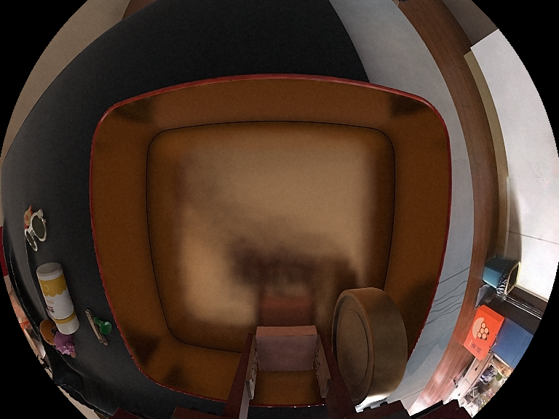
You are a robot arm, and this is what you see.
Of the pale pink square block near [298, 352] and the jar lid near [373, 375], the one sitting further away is the pale pink square block.
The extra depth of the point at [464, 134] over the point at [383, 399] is 63.3 cm.
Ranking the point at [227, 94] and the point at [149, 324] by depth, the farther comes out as the point at [149, 324].
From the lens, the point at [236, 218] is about 11.8 cm away.
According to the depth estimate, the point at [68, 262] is 13.1 cm from the camera.
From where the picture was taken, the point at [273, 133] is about 11.3 cm away.
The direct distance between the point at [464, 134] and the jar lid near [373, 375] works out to 145.7 cm.
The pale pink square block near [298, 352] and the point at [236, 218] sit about 9.6 cm from each other.
